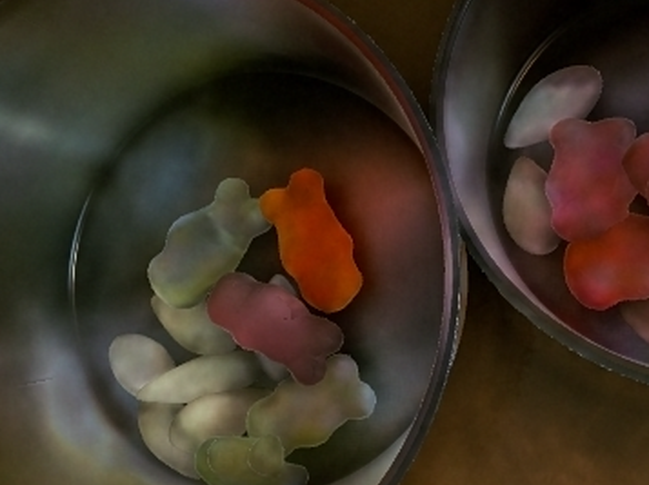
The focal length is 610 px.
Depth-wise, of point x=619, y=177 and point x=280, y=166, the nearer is point x=619, y=177.
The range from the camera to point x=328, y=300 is 104 mm.
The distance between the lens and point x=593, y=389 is 95 mm.
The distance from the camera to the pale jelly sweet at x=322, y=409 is 103 mm.
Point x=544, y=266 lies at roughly 101 mm from the camera.
